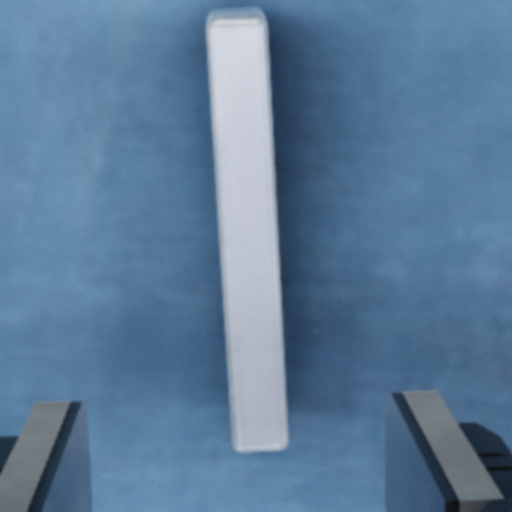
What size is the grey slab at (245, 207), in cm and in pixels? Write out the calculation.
True span: about 9.4 cm
Edges: (235, 7), (258, 451)
Span in pixels = sqrt((258 - 235)^2 + (451 - 7)^2) = 445 px
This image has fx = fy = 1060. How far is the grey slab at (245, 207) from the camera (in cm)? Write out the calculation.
Depth = focal length * true span / span in pixels = 1060 * 9.4 / 445 = 22.4 cm
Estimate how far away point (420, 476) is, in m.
0.130
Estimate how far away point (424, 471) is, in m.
0.127
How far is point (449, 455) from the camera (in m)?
0.128
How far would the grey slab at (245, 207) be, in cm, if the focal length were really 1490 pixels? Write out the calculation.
Depth = focal length * true span / span in pixels = 1490 * 9.4 / 445 = 31.5 cm
